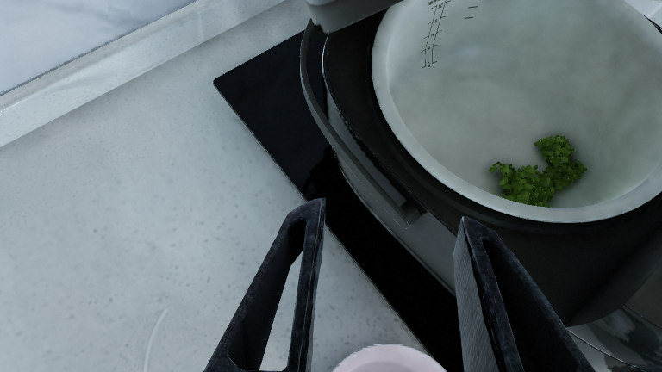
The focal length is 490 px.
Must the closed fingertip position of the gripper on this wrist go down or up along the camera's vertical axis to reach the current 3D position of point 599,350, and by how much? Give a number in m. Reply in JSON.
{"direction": "down", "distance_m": 0.085}

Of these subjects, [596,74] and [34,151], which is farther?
[34,151]

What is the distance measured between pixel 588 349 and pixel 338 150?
20.2 cm

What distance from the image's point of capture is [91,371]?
0.417 metres

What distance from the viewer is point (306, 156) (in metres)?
0.510

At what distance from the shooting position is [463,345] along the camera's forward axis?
0.341 ft

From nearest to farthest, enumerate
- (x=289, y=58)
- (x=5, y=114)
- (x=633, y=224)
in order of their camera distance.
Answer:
(x=633, y=224) → (x=5, y=114) → (x=289, y=58)

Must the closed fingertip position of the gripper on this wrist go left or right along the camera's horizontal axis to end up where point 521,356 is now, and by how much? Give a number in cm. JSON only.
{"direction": "right", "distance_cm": 2.5}

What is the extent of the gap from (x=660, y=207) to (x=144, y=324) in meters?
0.411

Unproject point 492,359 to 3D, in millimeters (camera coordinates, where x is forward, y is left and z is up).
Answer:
(80, -26, -28)

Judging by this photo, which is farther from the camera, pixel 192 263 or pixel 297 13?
pixel 297 13

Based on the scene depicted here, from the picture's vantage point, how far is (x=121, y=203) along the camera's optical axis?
48.2 cm

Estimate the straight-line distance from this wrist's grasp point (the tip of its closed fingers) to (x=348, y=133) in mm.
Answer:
241

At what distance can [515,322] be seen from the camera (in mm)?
101

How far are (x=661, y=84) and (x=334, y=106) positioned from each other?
24.7 cm

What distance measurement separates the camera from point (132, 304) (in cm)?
44.2

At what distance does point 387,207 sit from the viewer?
0.342 m

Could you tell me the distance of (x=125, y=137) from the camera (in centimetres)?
51.3

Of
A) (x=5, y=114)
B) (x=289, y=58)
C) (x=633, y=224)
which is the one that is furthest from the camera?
(x=289, y=58)

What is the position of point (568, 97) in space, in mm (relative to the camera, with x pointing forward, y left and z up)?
(466, -224, 83)

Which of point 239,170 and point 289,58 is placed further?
point 289,58

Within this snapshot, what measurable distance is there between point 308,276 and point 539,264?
0.829ft

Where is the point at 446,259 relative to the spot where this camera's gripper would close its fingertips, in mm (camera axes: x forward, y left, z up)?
(232, -70, -43)

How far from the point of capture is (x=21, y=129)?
0.500m

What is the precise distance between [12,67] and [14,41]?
0.030 meters

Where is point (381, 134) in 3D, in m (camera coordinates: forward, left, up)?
(0.345, -0.035, 0.036)

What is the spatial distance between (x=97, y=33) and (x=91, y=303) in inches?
10.40
